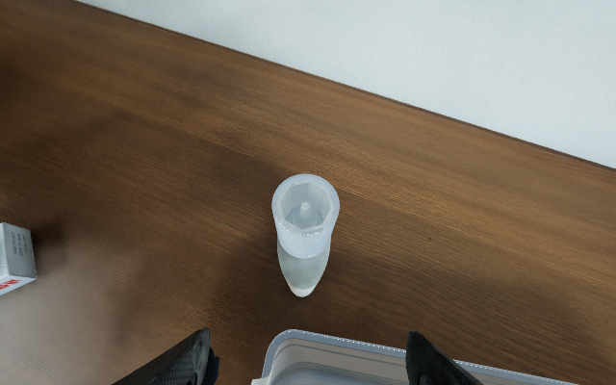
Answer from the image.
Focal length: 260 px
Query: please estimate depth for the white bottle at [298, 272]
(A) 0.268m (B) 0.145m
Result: B
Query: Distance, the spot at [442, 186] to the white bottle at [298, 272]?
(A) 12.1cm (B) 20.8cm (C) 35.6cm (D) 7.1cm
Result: B
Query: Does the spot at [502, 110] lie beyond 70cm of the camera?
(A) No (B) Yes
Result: A
